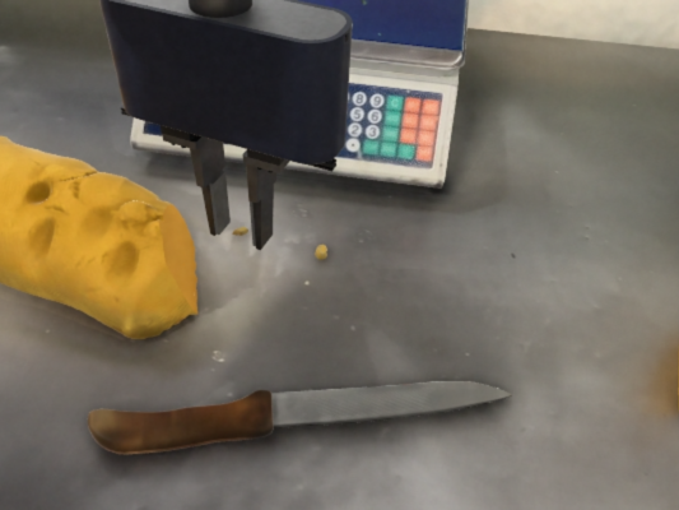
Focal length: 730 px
Is the surface at (x=370, y=10) nearer to the camera than the surface at (x=240, y=471), or the other way round?
1) the surface at (x=240, y=471)
2) the surface at (x=370, y=10)
1)

Quick one: the surface at (x=568, y=97) nearer the lens than the knife at (x=196, y=425)?
1) No
2) Yes
1)

What is the distance between the camera and the surface at (x=200, y=242)?
1) 0.07 metres
2) 0.31 metres
3) 0.67 metres
4) 0.15 metres
3)

